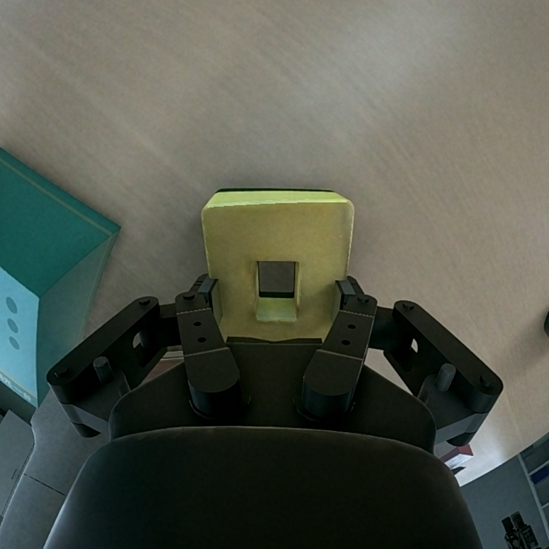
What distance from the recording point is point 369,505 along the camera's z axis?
0.019 metres

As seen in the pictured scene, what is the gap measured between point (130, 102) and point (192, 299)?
134 millimetres

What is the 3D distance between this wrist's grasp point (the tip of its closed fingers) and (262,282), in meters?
0.047

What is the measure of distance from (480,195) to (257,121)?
16.2 cm

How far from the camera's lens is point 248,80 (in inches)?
5.32

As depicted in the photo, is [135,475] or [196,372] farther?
[196,372]

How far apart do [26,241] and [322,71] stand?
0.192 metres

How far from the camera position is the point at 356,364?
2.51 inches

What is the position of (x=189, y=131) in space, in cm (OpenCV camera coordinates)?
(-5.1, -8.6, 15.0)

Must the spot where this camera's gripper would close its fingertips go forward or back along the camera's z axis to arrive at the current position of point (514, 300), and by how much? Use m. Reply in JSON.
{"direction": "forward", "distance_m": 0.051}

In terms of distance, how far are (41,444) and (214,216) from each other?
0.953 ft

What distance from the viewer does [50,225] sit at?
5.29 inches

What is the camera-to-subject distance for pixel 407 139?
5.82 inches

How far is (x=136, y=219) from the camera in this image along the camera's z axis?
179 millimetres

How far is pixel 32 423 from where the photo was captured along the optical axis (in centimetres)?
19.3

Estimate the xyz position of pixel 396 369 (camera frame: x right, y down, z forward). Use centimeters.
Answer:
(4.9, 3.8, 10.3)

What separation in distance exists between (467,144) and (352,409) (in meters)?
0.183

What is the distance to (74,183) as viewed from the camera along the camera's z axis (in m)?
0.164

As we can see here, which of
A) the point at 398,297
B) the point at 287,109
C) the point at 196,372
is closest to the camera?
the point at 196,372

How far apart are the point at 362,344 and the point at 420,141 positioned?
14.3 cm

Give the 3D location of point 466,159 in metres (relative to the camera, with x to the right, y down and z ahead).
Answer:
(0.130, -0.077, 0.150)

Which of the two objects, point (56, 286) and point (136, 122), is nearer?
point (56, 286)

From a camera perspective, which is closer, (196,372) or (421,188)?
(196,372)

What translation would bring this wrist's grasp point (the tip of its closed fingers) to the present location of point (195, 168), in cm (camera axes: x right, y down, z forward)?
(-5.0, -7.1, 0.7)

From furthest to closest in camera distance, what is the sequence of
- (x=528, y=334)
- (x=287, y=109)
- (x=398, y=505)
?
(x=528, y=334)
(x=287, y=109)
(x=398, y=505)

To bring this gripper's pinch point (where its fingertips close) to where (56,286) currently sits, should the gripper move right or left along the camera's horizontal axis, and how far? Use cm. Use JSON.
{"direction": "left", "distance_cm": 11.4}

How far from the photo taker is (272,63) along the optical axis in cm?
13.0
